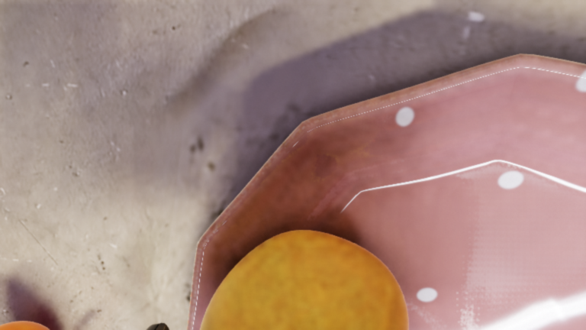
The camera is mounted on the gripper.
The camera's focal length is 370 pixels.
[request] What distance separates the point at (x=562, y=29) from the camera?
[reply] 9.7 centimeters
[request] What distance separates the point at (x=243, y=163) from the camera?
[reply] 13.0 centimeters
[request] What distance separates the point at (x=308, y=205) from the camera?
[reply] 10.9 centimeters
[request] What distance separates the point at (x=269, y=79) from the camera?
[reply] 12.0 centimeters
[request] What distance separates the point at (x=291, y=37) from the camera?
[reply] 11.5 centimeters
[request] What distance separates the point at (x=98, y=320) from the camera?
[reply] 16.8 centimeters
